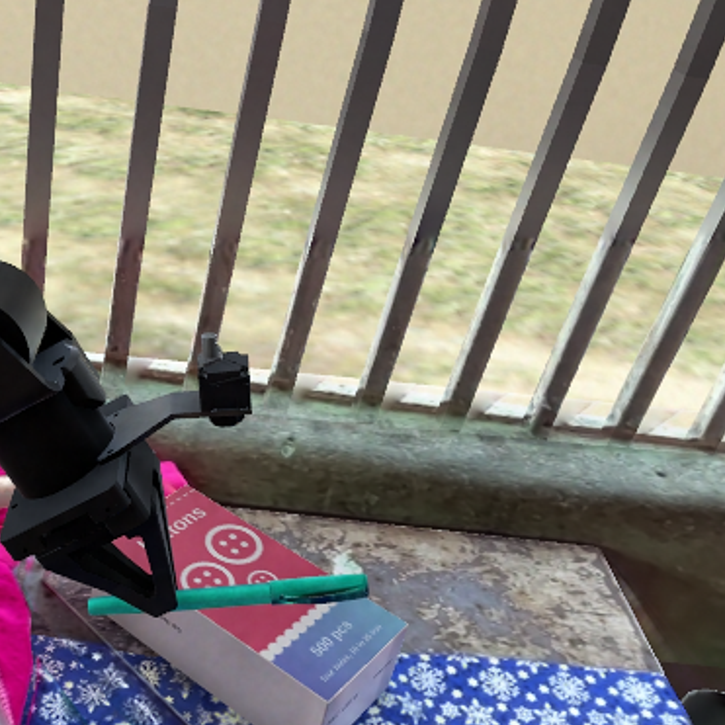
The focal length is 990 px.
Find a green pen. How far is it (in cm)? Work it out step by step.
Position in the image: (217, 595)
Edges: (178, 600), (271, 592)
Size in the image = sqrt((271 - 178)^2 + (600 - 592)^2) = 93 px
True size: about 5.1 cm
Depth = focal length * true size / size in the image = 990 * 5.1 / 93 = 54.3 cm
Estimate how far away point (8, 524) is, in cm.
47.6
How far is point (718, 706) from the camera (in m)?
0.792
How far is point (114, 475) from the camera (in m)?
0.462
